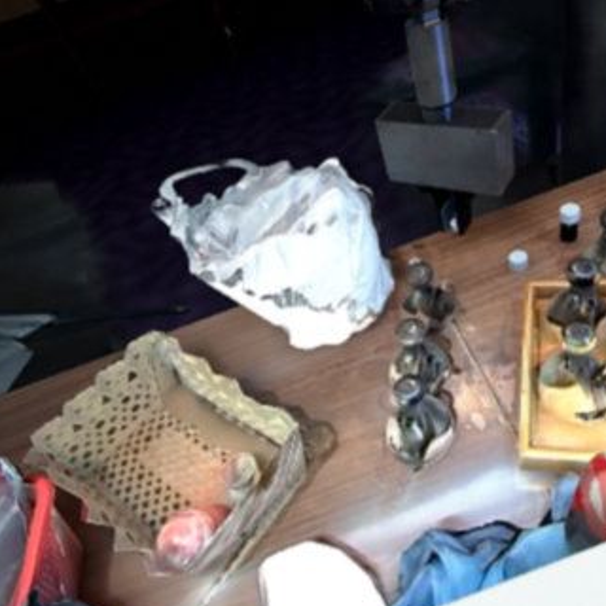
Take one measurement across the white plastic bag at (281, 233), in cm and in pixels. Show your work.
Physical size ≈ 23.9 cm
Endpoints: (234, 299), (334, 159)
Apparent size = √((334 - 234)² + (299 - 159)²) = 172 px
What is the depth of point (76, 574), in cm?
58.2
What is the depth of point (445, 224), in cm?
70.0
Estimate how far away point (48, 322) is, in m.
1.254
